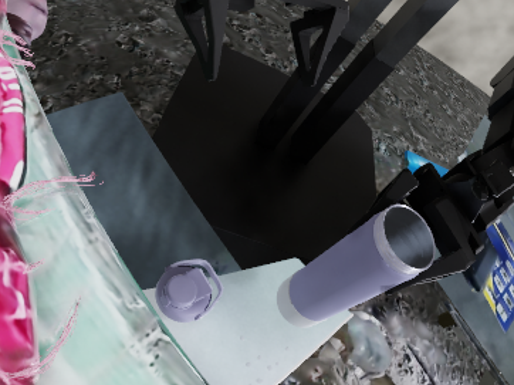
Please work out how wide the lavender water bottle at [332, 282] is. It's about 6.3 cm across.
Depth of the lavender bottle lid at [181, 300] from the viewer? Maybe 41.4 cm.
